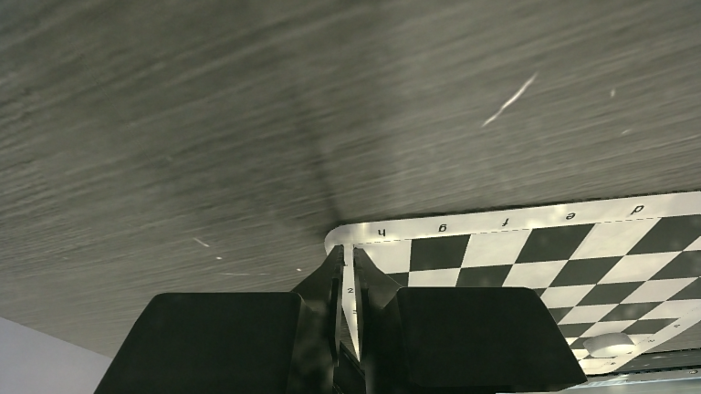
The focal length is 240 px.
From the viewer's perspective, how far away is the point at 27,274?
0.178 meters

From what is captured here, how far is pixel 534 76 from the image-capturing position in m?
0.095

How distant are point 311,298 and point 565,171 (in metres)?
0.140

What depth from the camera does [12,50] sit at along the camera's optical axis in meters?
0.088

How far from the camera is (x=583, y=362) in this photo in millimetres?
309

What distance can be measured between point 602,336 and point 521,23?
0.335 metres

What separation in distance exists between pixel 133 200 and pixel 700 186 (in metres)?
0.311

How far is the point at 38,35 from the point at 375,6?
0.119 m

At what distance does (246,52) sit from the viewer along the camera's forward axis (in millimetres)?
89

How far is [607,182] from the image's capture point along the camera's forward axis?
0.129 m

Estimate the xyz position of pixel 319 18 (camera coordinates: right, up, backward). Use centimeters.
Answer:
(-1.1, 6.1, -8.3)

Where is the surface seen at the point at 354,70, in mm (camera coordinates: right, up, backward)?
(2, 49, -94)

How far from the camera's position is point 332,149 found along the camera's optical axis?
115 mm

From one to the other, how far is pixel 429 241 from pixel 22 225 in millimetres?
249

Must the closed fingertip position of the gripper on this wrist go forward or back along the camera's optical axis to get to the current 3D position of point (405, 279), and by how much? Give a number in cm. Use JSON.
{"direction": "forward", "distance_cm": 4.1}

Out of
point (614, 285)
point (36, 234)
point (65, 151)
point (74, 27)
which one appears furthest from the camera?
point (614, 285)

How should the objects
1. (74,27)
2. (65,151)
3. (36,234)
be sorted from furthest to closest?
(36,234) → (65,151) → (74,27)

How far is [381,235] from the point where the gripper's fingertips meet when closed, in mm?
23

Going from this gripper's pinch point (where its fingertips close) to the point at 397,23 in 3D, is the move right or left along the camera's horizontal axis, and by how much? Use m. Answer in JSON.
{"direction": "right", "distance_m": 0.018}

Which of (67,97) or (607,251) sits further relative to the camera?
(607,251)

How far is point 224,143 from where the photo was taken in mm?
113

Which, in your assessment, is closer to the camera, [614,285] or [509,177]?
[509,177]

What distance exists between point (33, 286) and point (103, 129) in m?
0.188

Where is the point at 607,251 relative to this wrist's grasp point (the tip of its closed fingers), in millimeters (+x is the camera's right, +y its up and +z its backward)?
(176, -9, -21)

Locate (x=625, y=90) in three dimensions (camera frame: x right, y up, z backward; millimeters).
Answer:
(113, 44, -99)

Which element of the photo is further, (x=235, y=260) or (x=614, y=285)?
(x=614, y=285)

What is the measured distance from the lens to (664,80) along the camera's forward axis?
9.7cm
